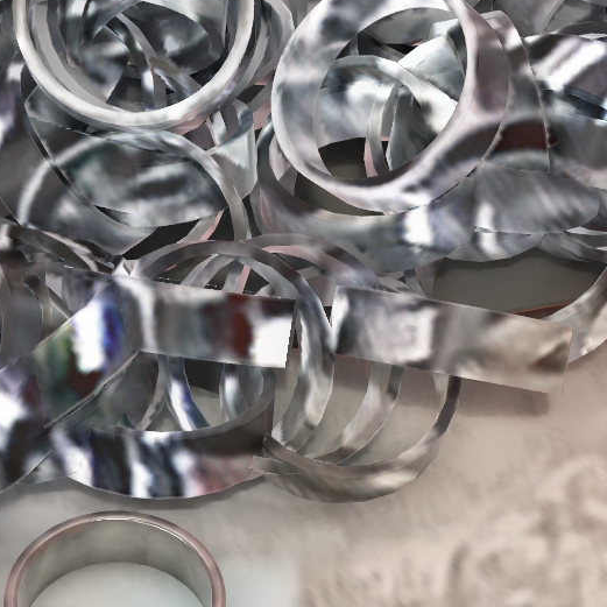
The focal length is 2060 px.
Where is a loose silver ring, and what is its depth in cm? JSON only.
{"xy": [122, 545], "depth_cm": 36.8}
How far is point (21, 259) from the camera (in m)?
0.383
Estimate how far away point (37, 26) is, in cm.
39.5
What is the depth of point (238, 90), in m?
0.415
